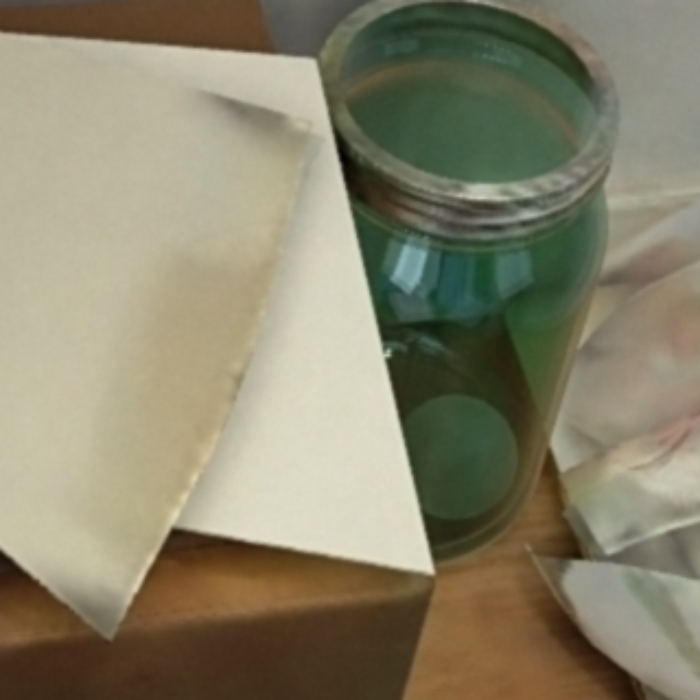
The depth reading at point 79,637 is 56 cm.
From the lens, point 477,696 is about 77 cm away.
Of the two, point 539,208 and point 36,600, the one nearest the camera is point 36,600.
